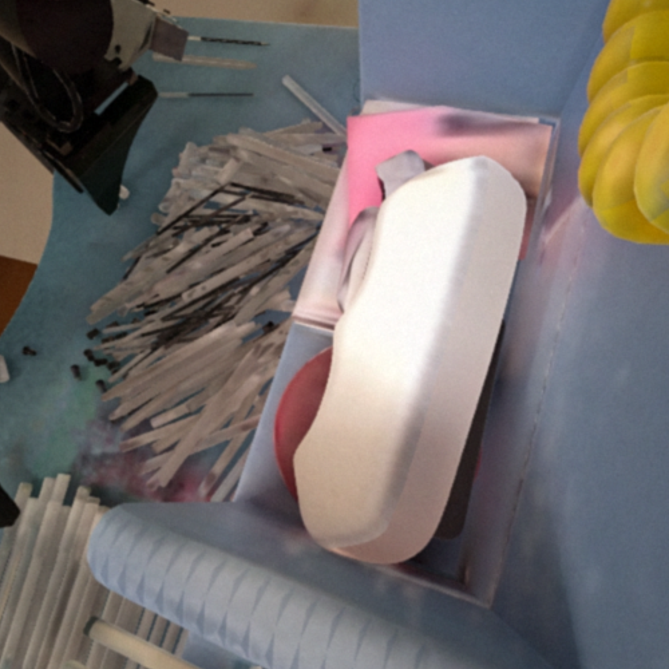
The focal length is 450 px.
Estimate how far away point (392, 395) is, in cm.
14.6
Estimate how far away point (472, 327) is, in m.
0.14
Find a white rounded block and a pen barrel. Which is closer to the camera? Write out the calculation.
White rounded block: at (442, 372), depth ~ 14.0 cm
Pen barrel: at (190, 268), depth ~ 39.4 cm
Comparison: 14.0 < 39.4
Closer: white rounded block
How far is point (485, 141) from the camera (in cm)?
22.4
